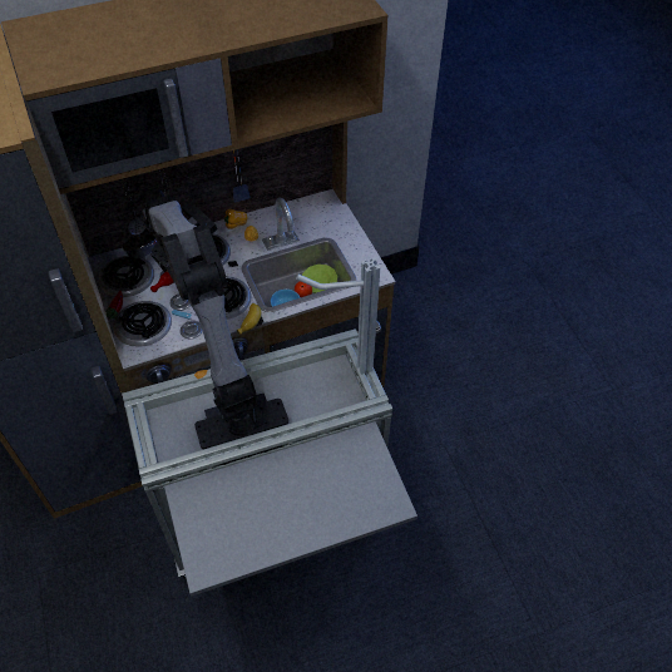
Q1. Depth of the microwave door at pixel x=85, y=115 from the viewer? [m]
A1. 1.44 meters

Q2. Depth of the spot at pixel x=104, y=302 from the viewer? [m]
A2. 1.93 meters

Q3. Depth of the spot at pixel x=528, y=258 from the viewer? [m]
A3. 2.80 meters

Q4. Depth of the spot at pixel x=572, y=235 from the viewer? [m]
A4. 2.88 meters

Q5. Depth of the fridge door at pixel x=77, y=433 from the viewer? [m]
A5. 1.93 meters

Q6. Depth of the spot at pixel x=414, y=31 from the viewer? [m]
A6. 2.01 meters

Q7. What's the straight distance from the spot at pixel x=104, y=302 over to the microwave door at pixel x=85, y=115? [m]
A7. 0.60 meters

